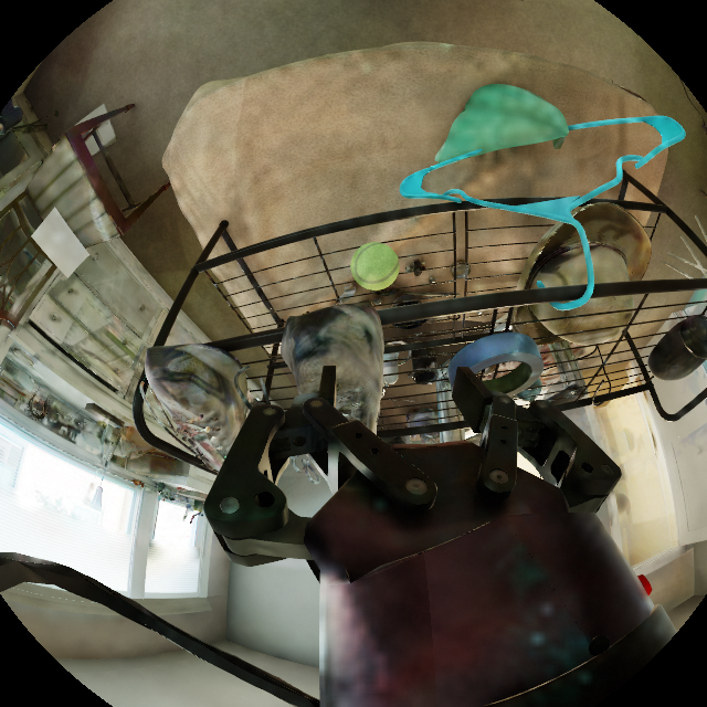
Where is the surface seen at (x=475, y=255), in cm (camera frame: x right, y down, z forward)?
(25.0, -20.0, 54.6)

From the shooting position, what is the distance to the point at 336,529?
6.5 centimetres

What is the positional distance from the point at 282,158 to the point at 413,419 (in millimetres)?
980

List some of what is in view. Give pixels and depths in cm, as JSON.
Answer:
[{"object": "blue plastic clothes hanger", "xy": [413, 188], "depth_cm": 37.2}, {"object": "paper", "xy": [73, 252], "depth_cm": 80.8}, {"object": "black metal rack", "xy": [314, 232], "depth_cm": 36.1}, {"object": "furniture", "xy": [80, 189], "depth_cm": 59.9}, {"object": "green ball", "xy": [371, 260], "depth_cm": 34.6}]

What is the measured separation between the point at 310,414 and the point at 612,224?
19.53 inches

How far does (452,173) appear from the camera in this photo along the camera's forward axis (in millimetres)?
400

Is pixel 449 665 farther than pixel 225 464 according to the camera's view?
No

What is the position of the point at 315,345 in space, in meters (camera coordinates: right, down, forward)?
(-0.025, -0.005, 0.192)

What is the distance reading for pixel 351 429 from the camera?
95 millimetres

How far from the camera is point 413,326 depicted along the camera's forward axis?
0.687m

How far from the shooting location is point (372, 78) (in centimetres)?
28.6

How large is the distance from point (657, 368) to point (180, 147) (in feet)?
2.716

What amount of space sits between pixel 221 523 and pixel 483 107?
49.8 cm

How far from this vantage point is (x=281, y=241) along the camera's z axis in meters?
0.371

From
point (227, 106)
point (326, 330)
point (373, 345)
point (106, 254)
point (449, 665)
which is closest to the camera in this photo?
point (449, 665)

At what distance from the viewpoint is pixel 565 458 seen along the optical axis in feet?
0.327

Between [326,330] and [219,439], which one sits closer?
[326,330]

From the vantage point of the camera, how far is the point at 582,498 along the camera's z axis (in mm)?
73
